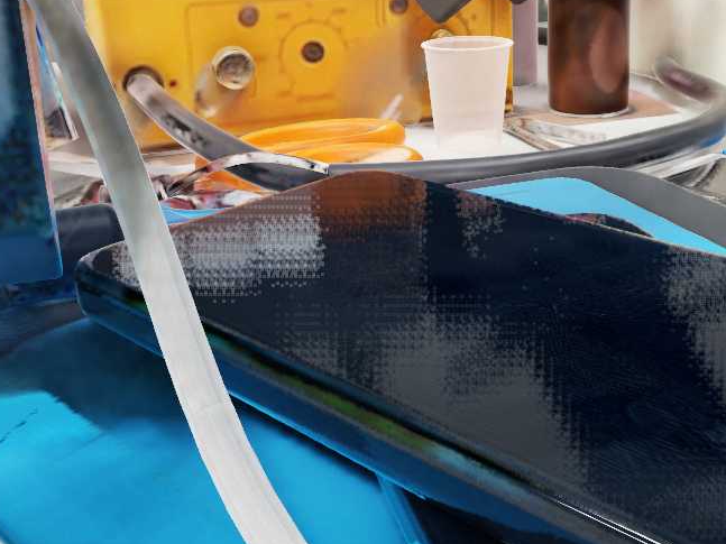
Edge to edge, the small plastic cup spans 2.9 centimeters.
In this photo, of the white cable and the small brown bottle @ 587,36, the one closer to the camera is the white cable.
